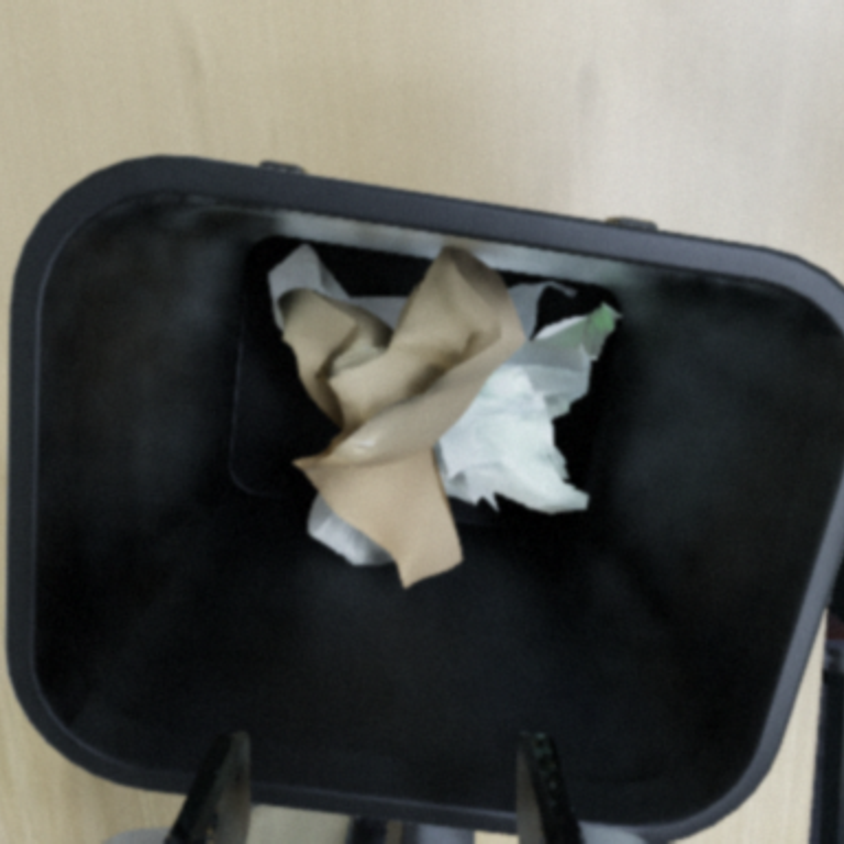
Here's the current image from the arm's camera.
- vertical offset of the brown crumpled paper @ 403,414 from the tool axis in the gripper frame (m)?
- Go 0.065 metres up.
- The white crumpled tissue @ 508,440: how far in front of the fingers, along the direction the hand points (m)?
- Estimated 0.119 metres.
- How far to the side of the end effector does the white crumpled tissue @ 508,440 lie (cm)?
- Around 4.0 centimetres right.
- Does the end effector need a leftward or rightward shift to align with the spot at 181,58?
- Left, no doubt.
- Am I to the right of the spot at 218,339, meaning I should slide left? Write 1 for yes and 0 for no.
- 1
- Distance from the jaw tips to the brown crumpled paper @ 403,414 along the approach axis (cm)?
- 8.2 centimetres along the approach axis.
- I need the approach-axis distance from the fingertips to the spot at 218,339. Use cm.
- 14.3 centimetres ahead.
